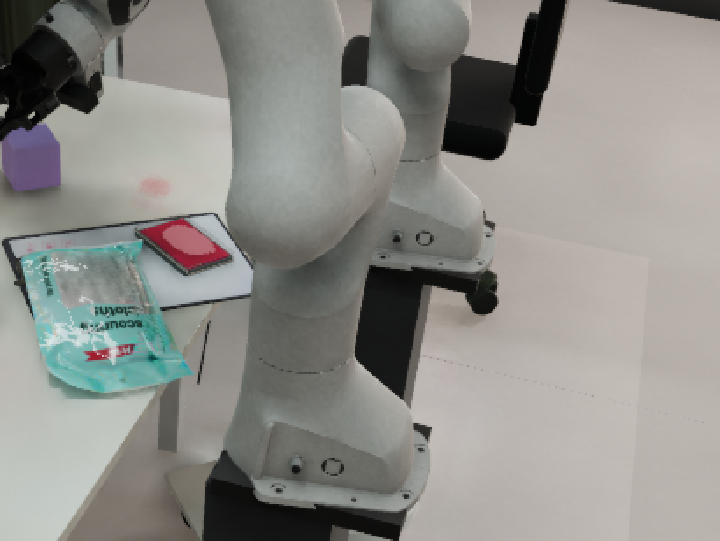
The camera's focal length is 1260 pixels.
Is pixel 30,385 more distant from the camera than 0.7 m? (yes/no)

yes

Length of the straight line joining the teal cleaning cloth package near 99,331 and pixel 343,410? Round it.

around 0.4 m

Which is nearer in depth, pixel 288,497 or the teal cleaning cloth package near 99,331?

pixel 288,497

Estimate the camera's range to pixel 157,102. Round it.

around 2.1 m

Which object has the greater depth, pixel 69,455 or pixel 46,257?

pixel 46,257

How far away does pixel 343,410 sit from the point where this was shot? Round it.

around 1.3 m

